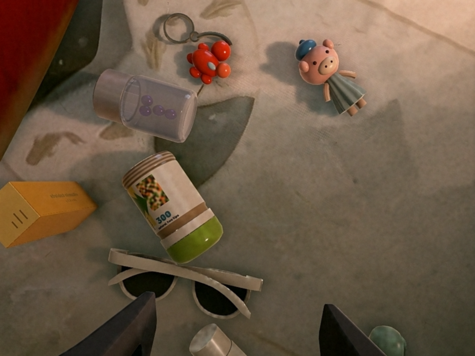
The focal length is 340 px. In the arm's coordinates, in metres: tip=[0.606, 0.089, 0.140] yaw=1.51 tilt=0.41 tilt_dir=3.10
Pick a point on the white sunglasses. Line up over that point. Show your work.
White sunglasses: at (221, 289)
Going straight down, the gripper lands at: (244, 232)
Gap right in the image ≈ -0.015 m
Gap up in the image ≈ -0.040 m
Image right, in the arm's axes = (cos(yaw), sin(yaw)) = (cos(1.51), sin(1.51)) = (0.061, 0.998)
Image up, in the arm's axes = (-sin(yaw), cos(yaw)) = (-0.998, 0.061)
Move = gap right * image right + gap up * image up = -0.015 * (0.061, 0.998) + (-0.040) * (-0.998, 0.061) = (0.039, -0.017) m
New position = tip + move = (0.606, 0.089) + (0.039, -0.017) = (0.645, 0.072) m
Distance to move = sqrt(0.039^2 + (-0.017)^2) = 0.043 m
Lined up to begin with (within 0.02 m)? 0.043 >= 0.02, so no
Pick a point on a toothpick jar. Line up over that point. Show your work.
Toothpick jar: at (168, 183)
Going straight down, the gripper lands at: (244, 232)
Gap right in the image ≈ -0.054 m
Gap up in the image ≈ 0.037 m
Image right, in the arm's axes = (cos(yaw), sin(yaw)) = (cos(1.51), sin(1.51)) = (0.061, 0.998)
Image up, in the arm's axes = (-sin(yaw), cos(yaw)) = (-0.998, 0.061)
Move = gap right * image right + gap up * image up = -0.054 * (0.061, 0.998) + 0.037 * (-0.998, 0.061) = (-0.040, -0.052) m
New position = tip + move = (0.606, 0.089) + (-0.040, -0.052) = (0.566, 0.037) m
Distance to move = sqrt((-0.040)^2 + (-0.052)^2) = 0.066 m
Lined up to begin with (within 0.02 m)? 0.066 >= 0.02, so no
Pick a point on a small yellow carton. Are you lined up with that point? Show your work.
Small yellow carton: at (55, 212)
Going straight down, the gripper lands at: (244, 232)
Gap right in the image ≈ -0.121 m
Gap up in the image ≈ 0.015 m
Image right, in the arm's axes = (cos(yaw), sin(yaw)) = (cos(1.51), sin(1.51)) = (0.061, 0.998)
Image up, in the arm's axes = (-sin(yaw), cos(yaw)) = (-0.998, 0.061)
Move = gap right * image right + gap up * image up = -0.121 * (0.061, 0.998) + 0.015 * (-0.998, 0.061) = (-0.022, -0.120) m
New position = tip + move = (0.606, 0.089) + (-0.022, -0.120) = (0.584, -0.031) m
Distance to move = sqrt((-0.022)^2 + (-0.120)^2) = 0.122 m
Lined up (within 0.02 m)? 0.122 >= 0.02, so no
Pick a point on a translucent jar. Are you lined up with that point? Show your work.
Translucent jar: at (142, 106)
Going straight down, the gripper lands at: (244, 232)
Gap right in the image ≈ -0.077 m
Gap up in the image ≈ 0.090 m
Image right, in the arm's axes = (cos(yaw), sin(yaw)) = (cos(1.51), sin(1.51)) = (0.061, 0.998)
Image up, in the arm's axes = (-sin(yaw), cos(yaw)) = (-0.998, 0.061)
Move = gap right * image right + gap up * image up = -0.077 * (0.061, 0.998) + 0.090 * (-0.998, 0.061) = (-0.095, -0.071) m
New position = tip + move = (0.606, 0.089) + (-0.095, -0.071) = (0.511, 0.018) m
Distance to move = sqrt((-0.095)^2 + (-0.071)^2) = 0.119 m
Lined up (within 0.02 m)? 0.119 >= 0.02, so no
